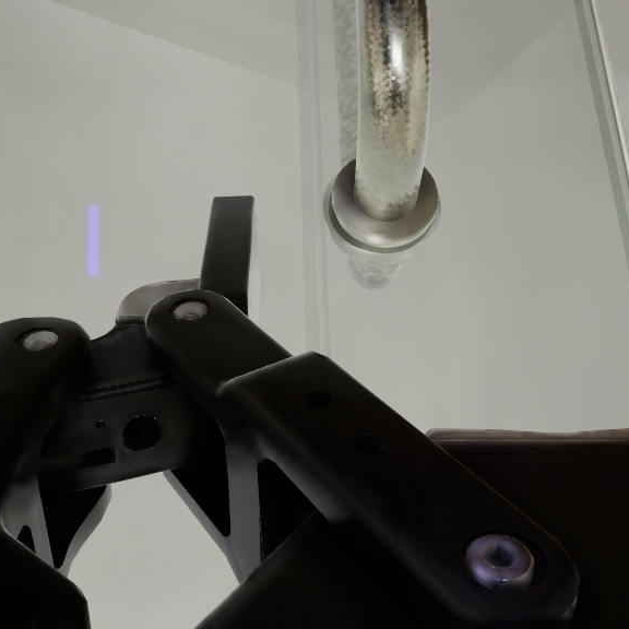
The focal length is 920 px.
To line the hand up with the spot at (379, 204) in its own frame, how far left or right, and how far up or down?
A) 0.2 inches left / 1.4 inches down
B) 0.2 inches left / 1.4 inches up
A) 0.2 inches left / 1.4 inches down
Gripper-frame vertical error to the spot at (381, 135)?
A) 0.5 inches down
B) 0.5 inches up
A) 0.5 inches down
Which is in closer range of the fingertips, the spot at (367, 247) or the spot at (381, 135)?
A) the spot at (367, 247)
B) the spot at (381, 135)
B) the spot at (381, 135)
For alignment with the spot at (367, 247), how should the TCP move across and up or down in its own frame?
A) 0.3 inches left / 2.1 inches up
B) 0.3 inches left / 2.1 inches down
B) 0.3 inches left / 2.1 inches down
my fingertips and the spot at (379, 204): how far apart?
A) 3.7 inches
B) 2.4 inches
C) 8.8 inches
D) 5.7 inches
A) 3.7 inches
